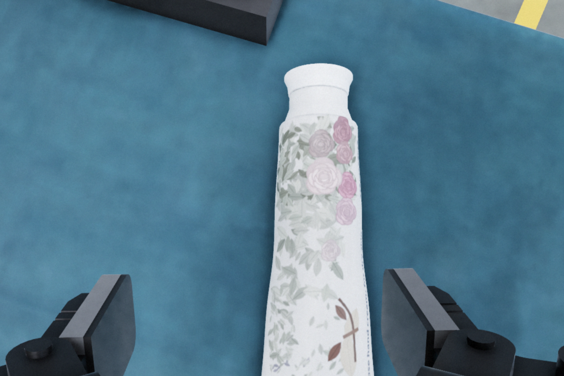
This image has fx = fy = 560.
### How far do the arm's fingertips sit from the white tube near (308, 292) (millimetres)?
approx. 79 mm

### Lateral shift needed to align the end effector with pixel (78, 261) (millimetres)?
82 mm left

### Robot self-check: advance 220 mm in gripper direction; still short of pixel (78, 261)? True or false?
false

### What is the projected distance from the fingertips to pixel (550, 56) along the approach direction (millimetres)?
approx. 149 mm

